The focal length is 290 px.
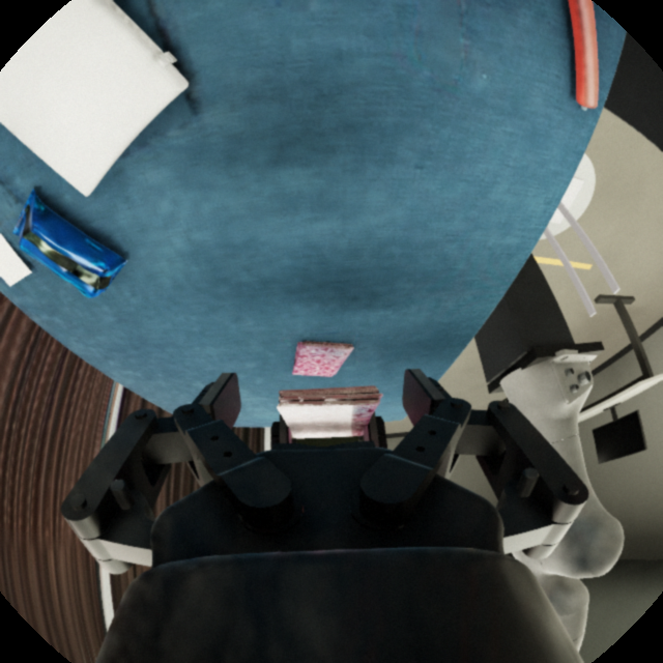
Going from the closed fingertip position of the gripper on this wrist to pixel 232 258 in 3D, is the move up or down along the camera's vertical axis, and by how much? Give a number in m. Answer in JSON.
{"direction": "up", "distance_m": 0.083}

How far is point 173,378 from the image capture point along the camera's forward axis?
421 mm

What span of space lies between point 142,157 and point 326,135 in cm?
10.9

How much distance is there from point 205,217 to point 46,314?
0.962 ft

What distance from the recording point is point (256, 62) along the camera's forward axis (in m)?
0.091

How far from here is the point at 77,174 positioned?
0.340 ft

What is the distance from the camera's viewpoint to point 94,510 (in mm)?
44

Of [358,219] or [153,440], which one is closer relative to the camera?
[153,440]

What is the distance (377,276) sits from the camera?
23.5 centimetres

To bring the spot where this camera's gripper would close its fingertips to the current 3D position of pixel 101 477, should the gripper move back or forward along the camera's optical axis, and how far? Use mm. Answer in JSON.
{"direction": "back", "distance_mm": 95}

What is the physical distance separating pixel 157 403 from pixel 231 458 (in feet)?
2.035

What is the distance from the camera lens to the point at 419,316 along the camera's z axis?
0.291 meters

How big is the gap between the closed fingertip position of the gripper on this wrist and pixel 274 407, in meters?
0.448

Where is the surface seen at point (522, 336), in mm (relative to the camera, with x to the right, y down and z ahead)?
(319, 8, 413)

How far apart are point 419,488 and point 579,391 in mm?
526

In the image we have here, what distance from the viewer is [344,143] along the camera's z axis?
135 mm

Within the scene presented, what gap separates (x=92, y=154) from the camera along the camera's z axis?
0.320ft

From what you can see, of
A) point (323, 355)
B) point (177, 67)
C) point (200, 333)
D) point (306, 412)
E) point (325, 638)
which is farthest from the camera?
point (323, 355)

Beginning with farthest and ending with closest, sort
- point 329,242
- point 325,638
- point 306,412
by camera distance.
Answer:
1. point 329,242
2. point 306,412
3. point 325,638

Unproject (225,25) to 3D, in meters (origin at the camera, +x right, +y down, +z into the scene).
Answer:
(-0.047, -0.137, 0.071)

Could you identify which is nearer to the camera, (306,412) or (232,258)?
(306,412)

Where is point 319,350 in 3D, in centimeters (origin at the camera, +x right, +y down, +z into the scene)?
(-1.4, 2.2, 33.0)

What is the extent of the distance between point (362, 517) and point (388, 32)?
0.178m

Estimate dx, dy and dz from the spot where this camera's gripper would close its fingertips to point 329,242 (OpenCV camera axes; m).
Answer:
(0.004, -0.091, 0.051)

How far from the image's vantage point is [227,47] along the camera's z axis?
81 mm

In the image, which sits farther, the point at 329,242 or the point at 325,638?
the point at 329,242

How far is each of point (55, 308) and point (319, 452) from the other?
0.367 meters
